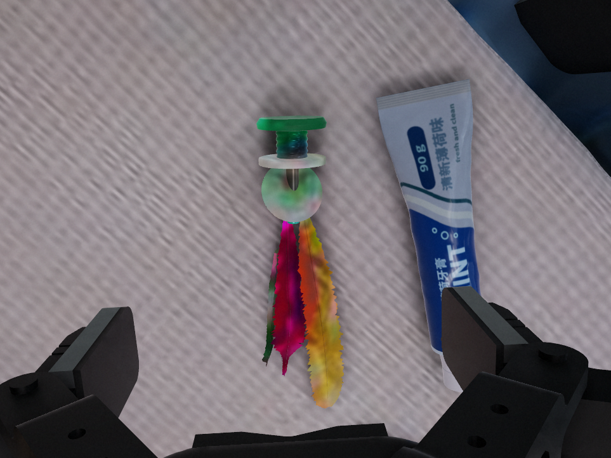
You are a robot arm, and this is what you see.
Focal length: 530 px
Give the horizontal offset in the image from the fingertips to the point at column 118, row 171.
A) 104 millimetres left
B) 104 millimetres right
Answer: A
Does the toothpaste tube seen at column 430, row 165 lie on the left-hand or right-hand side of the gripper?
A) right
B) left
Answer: A
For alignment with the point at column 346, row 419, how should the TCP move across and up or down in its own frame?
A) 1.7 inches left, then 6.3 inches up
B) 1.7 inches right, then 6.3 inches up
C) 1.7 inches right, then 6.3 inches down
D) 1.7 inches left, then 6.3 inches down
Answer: C
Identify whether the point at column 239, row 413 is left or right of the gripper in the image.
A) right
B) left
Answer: B
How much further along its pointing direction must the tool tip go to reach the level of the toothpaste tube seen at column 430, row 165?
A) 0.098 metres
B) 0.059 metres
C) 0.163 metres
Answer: C
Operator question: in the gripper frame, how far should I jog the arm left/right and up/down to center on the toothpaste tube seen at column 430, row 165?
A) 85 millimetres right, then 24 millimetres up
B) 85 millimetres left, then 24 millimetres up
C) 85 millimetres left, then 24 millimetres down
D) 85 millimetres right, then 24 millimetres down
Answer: A
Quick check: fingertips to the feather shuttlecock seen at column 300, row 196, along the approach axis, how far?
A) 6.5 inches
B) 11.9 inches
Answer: A
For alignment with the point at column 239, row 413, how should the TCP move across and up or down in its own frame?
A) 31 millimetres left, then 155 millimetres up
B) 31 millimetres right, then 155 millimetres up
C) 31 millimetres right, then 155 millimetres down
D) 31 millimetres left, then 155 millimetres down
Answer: D
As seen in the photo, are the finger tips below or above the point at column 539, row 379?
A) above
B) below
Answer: A
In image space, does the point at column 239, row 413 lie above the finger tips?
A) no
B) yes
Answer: A
